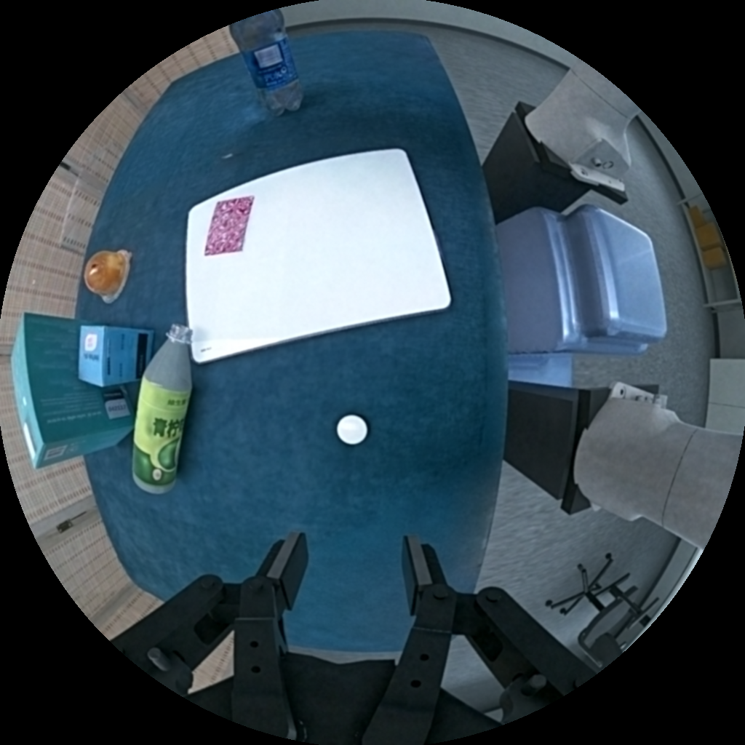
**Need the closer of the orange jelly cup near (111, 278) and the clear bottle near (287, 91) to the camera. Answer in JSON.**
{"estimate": "clear bottle"}

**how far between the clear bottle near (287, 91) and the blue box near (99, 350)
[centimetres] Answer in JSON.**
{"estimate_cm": 41.2}

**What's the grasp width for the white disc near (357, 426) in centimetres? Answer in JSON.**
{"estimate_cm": 2.8}

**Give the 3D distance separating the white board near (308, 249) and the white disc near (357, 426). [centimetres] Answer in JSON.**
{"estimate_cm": 18.8}

